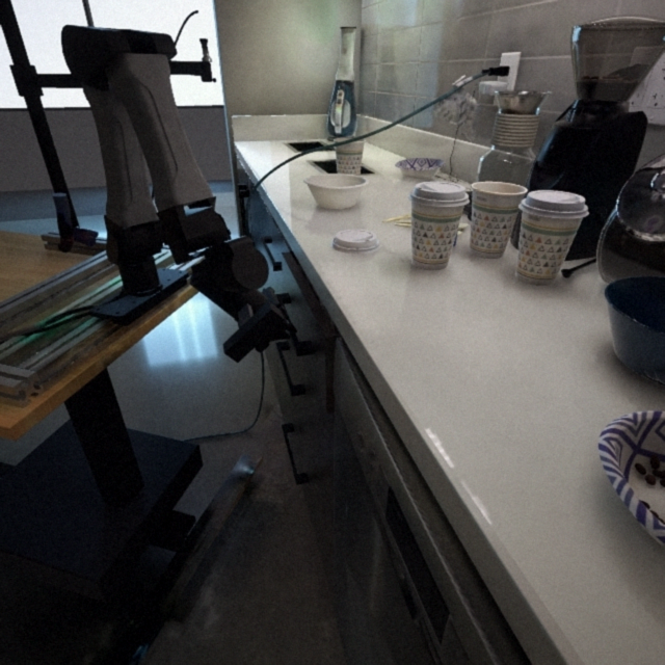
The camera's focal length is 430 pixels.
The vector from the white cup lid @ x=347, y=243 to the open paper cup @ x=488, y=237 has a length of 240 mm.
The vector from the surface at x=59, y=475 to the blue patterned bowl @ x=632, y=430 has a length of 1387 mm.
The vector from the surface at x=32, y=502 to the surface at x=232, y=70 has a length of 1761 mm.
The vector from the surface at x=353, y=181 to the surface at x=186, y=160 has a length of 576 mm.
